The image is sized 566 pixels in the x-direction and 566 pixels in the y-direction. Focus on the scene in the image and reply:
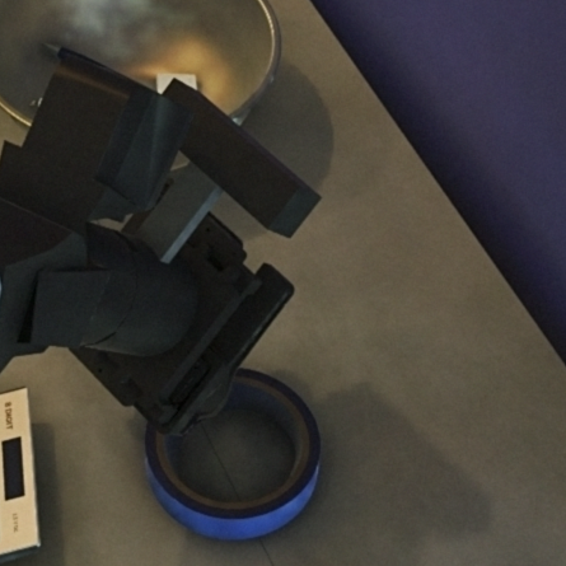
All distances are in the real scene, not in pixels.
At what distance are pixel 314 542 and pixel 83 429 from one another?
15.0 centimetres

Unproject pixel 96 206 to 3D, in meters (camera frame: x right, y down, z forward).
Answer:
(-0.076, -0.031, 0.526)

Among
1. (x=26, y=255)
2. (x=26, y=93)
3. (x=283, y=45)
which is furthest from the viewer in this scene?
(x=283, y=45)

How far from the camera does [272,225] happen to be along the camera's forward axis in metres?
0.59

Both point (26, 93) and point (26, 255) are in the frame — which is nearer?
point (26, 255)

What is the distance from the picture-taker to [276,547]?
70.2 cm

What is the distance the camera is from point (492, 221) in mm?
857

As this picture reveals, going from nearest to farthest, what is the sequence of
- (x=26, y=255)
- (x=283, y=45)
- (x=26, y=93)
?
(x=26, y=255), (x=26, y=93), (x=283, y=45)

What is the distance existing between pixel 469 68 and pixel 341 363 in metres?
0.21

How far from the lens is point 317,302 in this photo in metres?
0.80

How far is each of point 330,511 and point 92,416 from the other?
5.88 inches

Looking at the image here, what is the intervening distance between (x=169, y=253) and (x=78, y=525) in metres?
0.18

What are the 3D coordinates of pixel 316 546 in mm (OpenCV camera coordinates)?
(18, 146, 703)

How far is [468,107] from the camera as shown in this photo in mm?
833

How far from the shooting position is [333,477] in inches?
28.71

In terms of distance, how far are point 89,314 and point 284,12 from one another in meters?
0.49

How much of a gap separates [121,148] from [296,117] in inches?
14.64

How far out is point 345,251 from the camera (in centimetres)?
82.9

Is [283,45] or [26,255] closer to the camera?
[26,255]

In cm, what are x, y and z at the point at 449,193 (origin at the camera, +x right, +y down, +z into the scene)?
(11.8, -6.3, 90.0)

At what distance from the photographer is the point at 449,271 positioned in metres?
0.82

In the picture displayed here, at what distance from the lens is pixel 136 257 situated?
589mm
